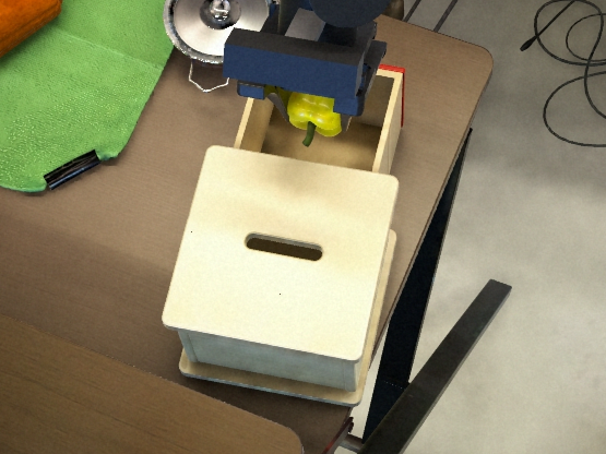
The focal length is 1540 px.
In the real scene, point <465, 116> and point <266, 220> are separated by 24 cm, point to point.
Of point <169, 8> and point <468, 38>, the more distant from the viewpoint is point <468, 38>.
Point <342, 128> lies at a distance from point <169, 8> of about 22 cm.
The distance from the camera to point <266, 220> is 114 cm.
Measured from the camera, point <110, 158> is 129 cm away.
The photo places point <371, 146> at a depth of 127 cm.
